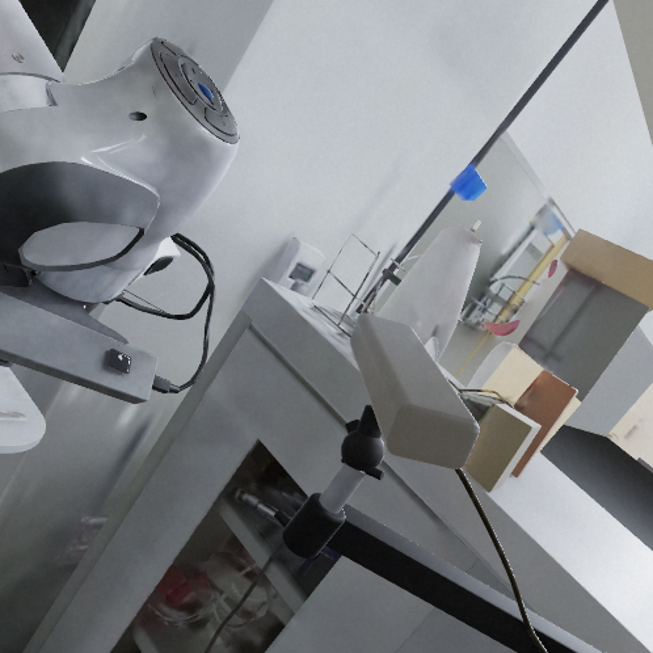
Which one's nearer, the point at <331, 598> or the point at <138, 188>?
The point at <138, 188>
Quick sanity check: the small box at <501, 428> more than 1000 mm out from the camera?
No
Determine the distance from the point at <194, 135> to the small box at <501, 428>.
400 mm
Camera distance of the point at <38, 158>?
346 mm
